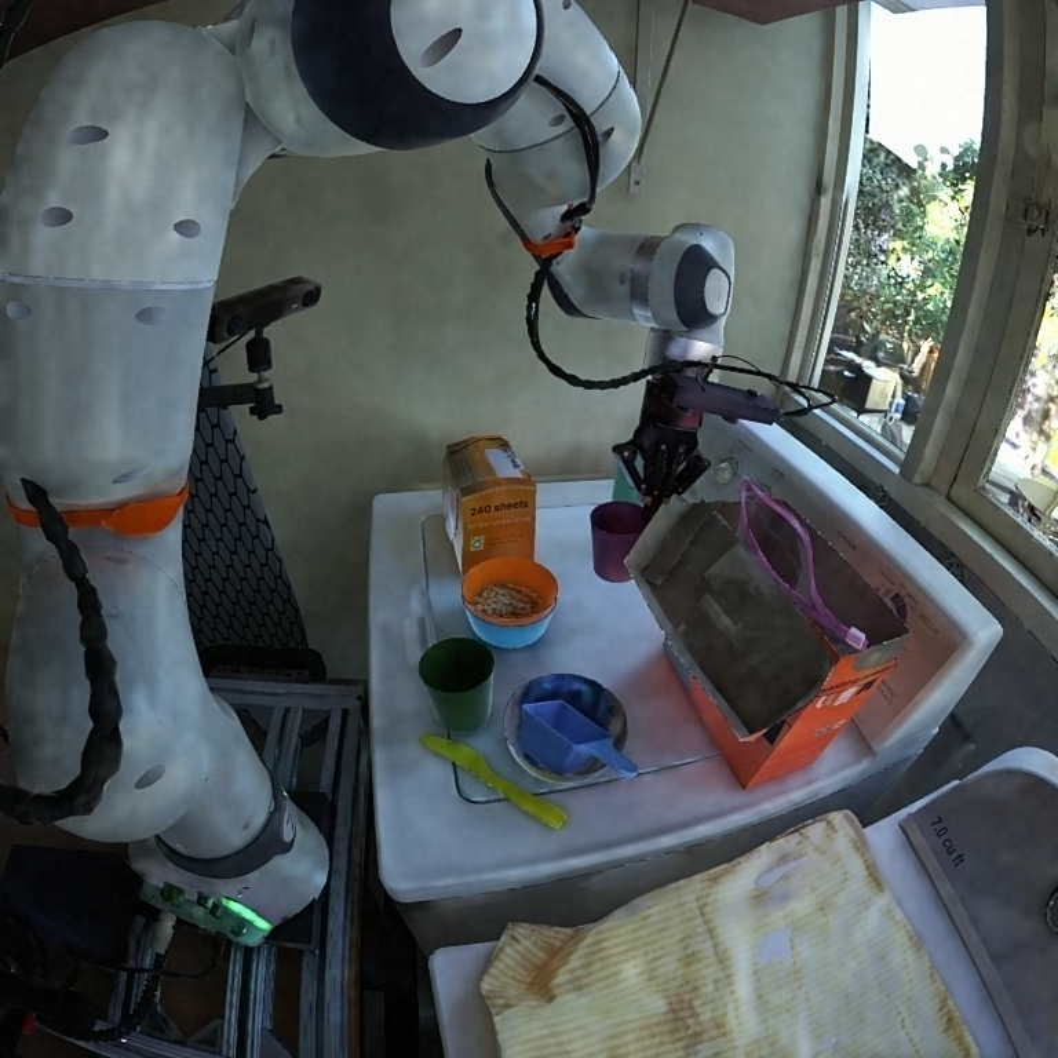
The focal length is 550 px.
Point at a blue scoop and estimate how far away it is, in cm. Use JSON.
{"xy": [557, 744], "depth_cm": 47.5}
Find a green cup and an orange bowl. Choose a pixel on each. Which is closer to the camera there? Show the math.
Green cup: at (464, 664), depth ≈ 57.8 cm
Orange bowl: at (474, 579), depth ≈ 69.4 cm
Depths: 57.8 < 69.4
Closer: green cup
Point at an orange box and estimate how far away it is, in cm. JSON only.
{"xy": [485, 473], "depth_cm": 76.5}
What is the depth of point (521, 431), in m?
1.012
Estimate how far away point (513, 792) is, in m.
0.492
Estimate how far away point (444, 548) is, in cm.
82.4
